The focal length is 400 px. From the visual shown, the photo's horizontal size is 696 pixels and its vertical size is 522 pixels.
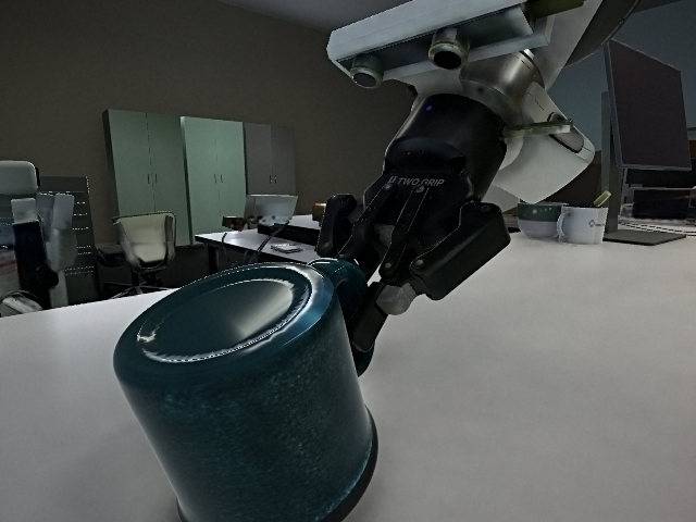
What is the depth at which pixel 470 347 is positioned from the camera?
0.385m

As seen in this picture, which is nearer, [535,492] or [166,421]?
[166,421]

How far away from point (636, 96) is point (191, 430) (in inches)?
48.45

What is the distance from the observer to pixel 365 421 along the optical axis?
19.5 centimetres

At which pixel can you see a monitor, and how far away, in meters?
(656,97), 1.062 meters

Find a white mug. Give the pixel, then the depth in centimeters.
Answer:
(584, 223), 99.5 centimeters

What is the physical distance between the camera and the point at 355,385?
0.182 metres

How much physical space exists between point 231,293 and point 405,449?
0.140 metres

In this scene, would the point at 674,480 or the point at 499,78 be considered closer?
the point at 674,480

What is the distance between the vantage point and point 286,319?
0.524 feet

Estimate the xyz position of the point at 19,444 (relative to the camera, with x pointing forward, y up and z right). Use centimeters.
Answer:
(24.3, -11.1, -19.9)

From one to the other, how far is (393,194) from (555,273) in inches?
21.35

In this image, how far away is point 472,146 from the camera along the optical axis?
25.4cm

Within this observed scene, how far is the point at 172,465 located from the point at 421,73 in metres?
0.263

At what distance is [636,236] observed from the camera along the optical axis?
1089mm

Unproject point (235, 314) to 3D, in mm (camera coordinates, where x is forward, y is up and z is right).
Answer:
(172, -23, -48)

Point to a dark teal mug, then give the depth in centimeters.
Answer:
(271, 383), 13.9 centimeters

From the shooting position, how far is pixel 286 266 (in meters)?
0.202

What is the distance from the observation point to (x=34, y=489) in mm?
207

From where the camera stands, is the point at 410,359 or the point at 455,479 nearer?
the point at 455,479
